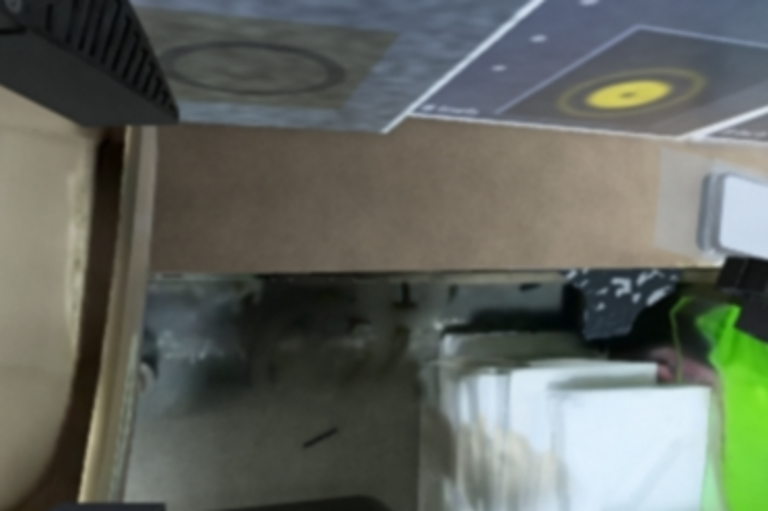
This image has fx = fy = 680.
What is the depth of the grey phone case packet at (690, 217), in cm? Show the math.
Actual size ≈ 10.1 cm
Edges: (687, 255), (696, 154)
Size in the image = √((696 − 687)² + (255 − 154)²) = 101 px
Distance = focal length × actual size ÷ size in the image = 680 × 10.1 ÷ 101 = 68.0 cm
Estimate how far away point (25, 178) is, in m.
0.43
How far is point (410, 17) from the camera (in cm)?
34.3
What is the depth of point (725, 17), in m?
0.40
